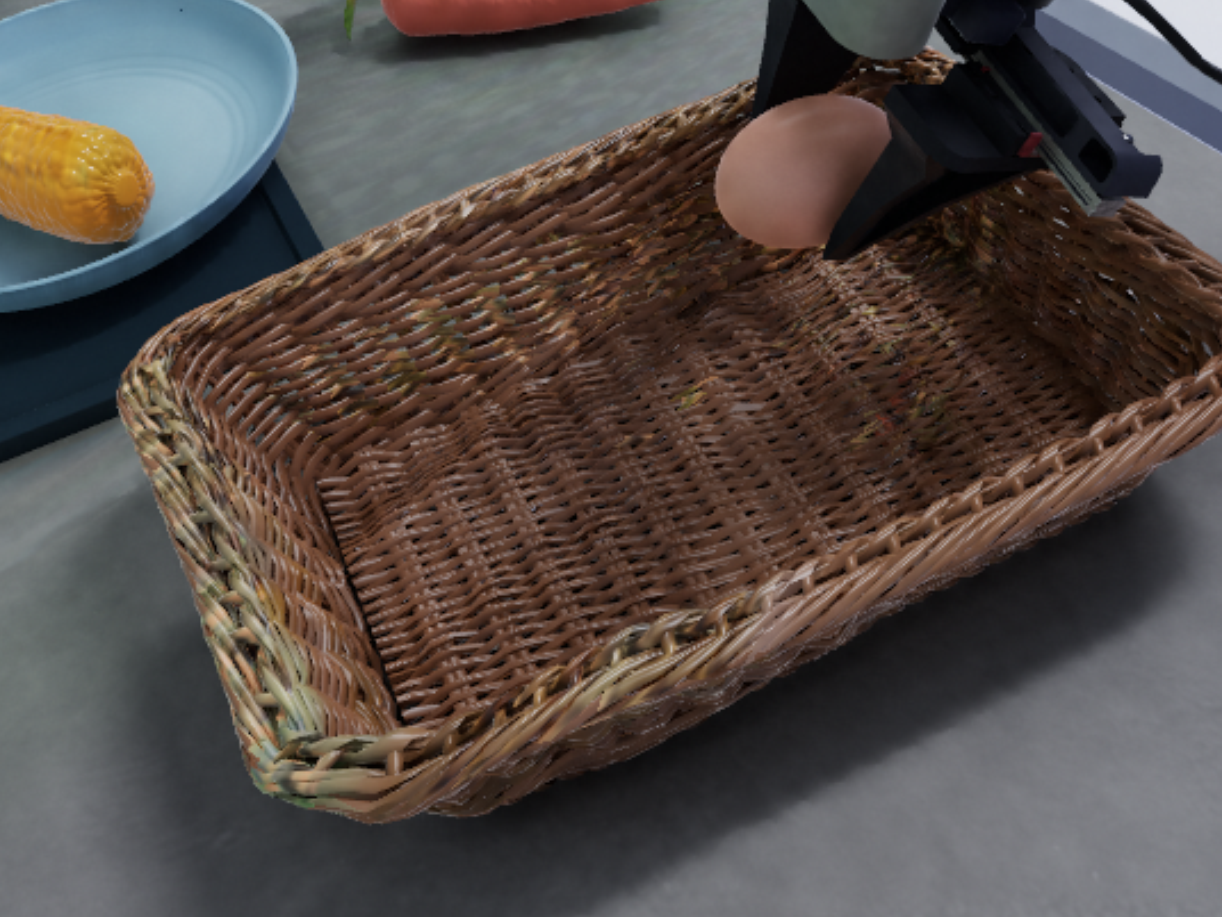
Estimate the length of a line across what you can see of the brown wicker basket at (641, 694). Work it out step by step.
Actual size ≈ 28.4 cm
Edge pixels: (203, 627), (1141, 205)
Size in the image = √((1141 − 203)² + (627 − 205)²) = 1029 px
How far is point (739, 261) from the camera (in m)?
0.576
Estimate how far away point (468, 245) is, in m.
0.549
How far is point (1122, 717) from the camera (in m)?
0.439
